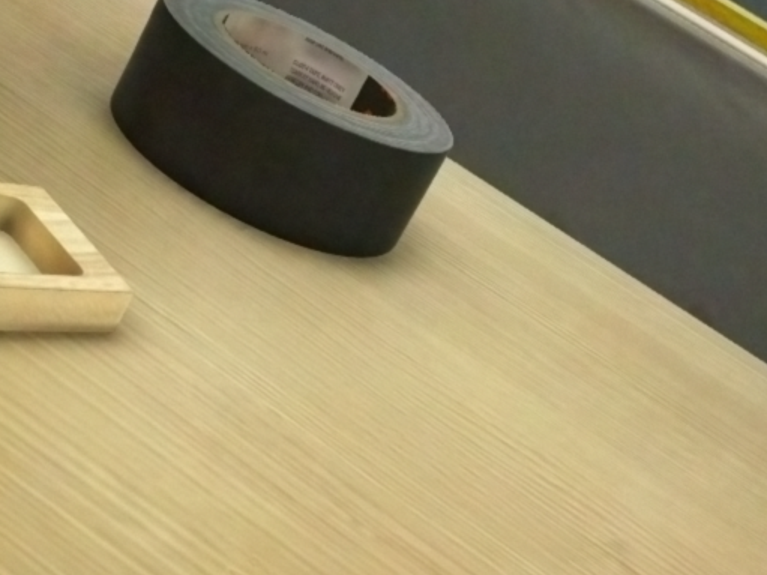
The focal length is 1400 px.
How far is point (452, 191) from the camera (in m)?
0.671
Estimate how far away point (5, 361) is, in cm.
35.2
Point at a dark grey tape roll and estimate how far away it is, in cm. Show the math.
Location: (243, 134)
Edges: (133, 51), (423, 196)
Size in the image = √((423 - 133)² + (196 - 51)²) = 324 px
True size ≈ 12.1 cm
Depth = focal length · true size / size in the image = 1400 · 12.1 / 324 = 52.3 cm
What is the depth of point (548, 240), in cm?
68.0
